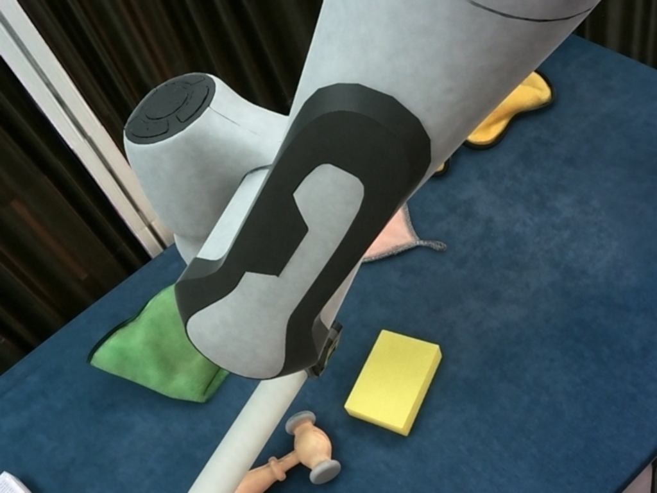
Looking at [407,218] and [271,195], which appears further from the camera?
[407,218]

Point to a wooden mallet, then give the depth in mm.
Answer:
(314, 442), 788 mm

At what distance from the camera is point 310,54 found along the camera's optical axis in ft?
1.136

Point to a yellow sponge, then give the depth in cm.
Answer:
[398, 356], 83.4 cm

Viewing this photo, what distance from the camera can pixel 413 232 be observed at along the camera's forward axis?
95.6 cm

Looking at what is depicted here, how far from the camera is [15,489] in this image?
0.840 m

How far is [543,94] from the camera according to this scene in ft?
3.360

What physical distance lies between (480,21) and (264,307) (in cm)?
20.3

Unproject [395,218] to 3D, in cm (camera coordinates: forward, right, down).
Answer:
(97.3, 8.3, -3.5)

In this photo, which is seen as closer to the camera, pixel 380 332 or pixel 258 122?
pixel 258 122

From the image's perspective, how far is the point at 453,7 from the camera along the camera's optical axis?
294 mm

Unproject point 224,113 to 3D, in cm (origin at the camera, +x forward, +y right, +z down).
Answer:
(50.5, -6.7, -8.5)

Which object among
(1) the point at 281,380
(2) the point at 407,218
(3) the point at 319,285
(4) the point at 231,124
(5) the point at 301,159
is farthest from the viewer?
(2) the point at 407,218

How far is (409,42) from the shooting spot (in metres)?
0.310

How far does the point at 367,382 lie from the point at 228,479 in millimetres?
190

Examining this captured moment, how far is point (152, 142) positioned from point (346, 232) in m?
0.187

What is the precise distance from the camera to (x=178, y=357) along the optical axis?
0.898 meters

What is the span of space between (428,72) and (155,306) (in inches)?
27.20

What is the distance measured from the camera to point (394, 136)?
0.324 meters
